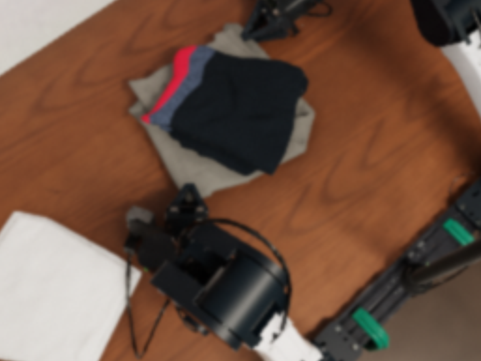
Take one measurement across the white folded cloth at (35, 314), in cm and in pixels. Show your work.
Physical size ≈ 21.5 cm
Endpoints: (13, 360), (75, 233)
Size in the image = √((75 − 13)² + (360 − 233)²) = 141 px
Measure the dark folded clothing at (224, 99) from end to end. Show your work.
Physical size ≈ 22.5 cm
Endpoints: (174, 76), (293, 132)
Size in the image = √((293 − 174)² + (132 − 76)²) = 132 px
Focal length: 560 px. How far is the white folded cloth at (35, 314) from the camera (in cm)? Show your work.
Depth = focal length × physical size / size in the image = 560 × 21.5 / 141 = 85.4 cm
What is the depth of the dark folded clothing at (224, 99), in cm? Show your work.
Depth = focal length × physical size / size in the image = 560 × 22.5 / 132 = 95.5 cm
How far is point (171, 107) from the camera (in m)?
0.946
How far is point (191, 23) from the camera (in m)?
1.117
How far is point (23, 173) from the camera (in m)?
0.989
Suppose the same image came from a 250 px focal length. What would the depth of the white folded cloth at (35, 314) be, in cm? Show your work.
Depth = focal length × physical size / size in the image = 250 × 21.5 / 141 = 38.1 cm
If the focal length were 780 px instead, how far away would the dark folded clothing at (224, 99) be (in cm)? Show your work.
Depth = focal length × physical size / size in the image = 780 × 22.5 / 132 = 133.0 cm
